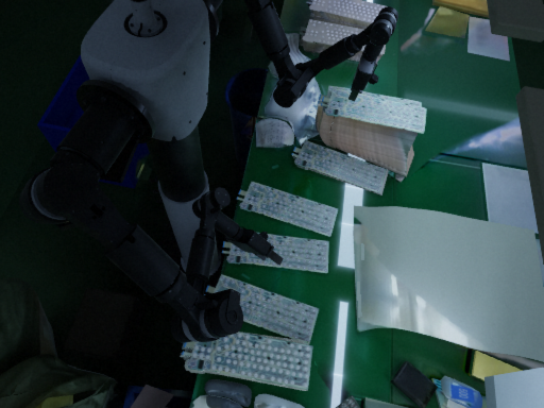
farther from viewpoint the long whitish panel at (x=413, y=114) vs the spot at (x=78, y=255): the spot at (x=78, y=255)
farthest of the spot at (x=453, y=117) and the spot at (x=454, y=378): the spot at (x=453, y=117)
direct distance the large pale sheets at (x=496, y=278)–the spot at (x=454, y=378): 0.36 m
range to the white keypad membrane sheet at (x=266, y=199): 1.51 m
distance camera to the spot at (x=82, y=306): 1.82 m
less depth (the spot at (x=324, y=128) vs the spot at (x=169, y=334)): the spot at (x=324, y=128)
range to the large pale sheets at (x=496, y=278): 1.36 m
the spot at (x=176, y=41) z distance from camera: 0.85 m
